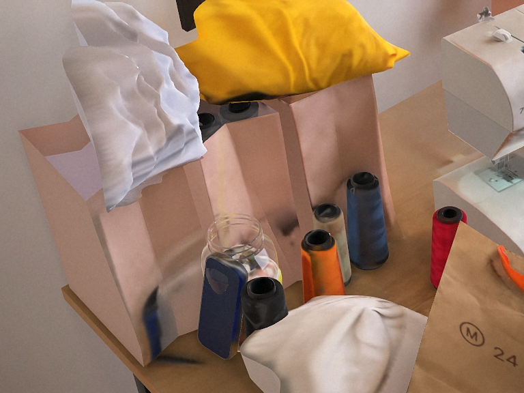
Measured end to end, the blue thread cone @ (360, 248) is approximately 5.3 inches.
The scene depth at the orange thread cone @ (323, 260) is 48.0 inches.
The real-world width of the blue thread cone @ (360, 248) is close to 1.9 inches.
The width of the black thread cone @ (256, 298) is 2.0 inches.
In the real scene, the orange thread cone @ (323, 260) and the black thread cone @ (256, 298) are separated by 4.7 inches, point to point.
The dark blue case @ (228, 306) appears at a camera distance of 47.0 inches.
